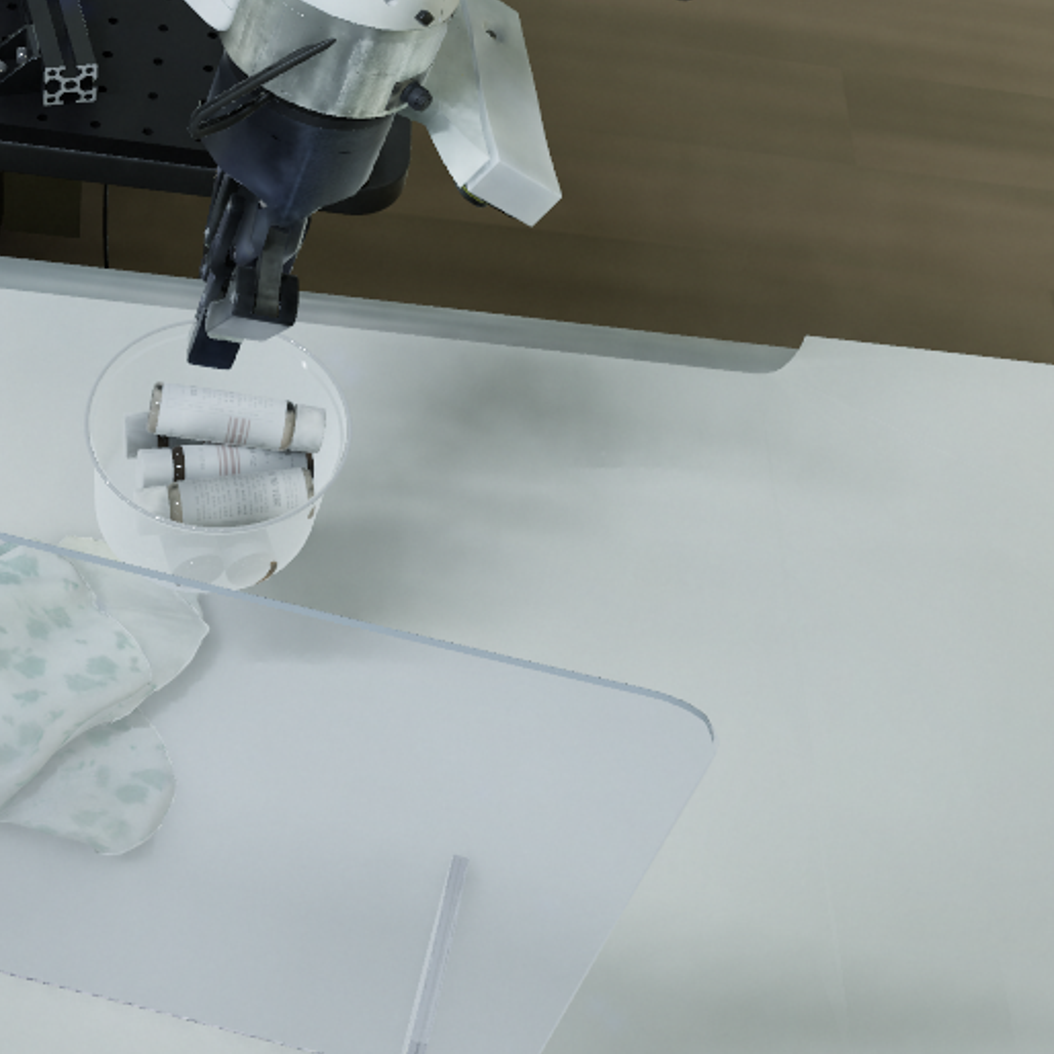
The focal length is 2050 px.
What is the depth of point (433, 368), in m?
1.179
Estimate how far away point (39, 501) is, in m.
1.062
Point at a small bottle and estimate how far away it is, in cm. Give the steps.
Location: (251, 427)
Opposite edges: (150, 406), (295, 427)
Span in the image = √((295 − 150)² + (427 − 406)²) = 147 px
Real span ≈ 6.5 cm
Distance from the camera = focal length × real span / span in the image = 2050 × 6.5 / 147 = 90.6 cm
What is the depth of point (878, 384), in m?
1.251
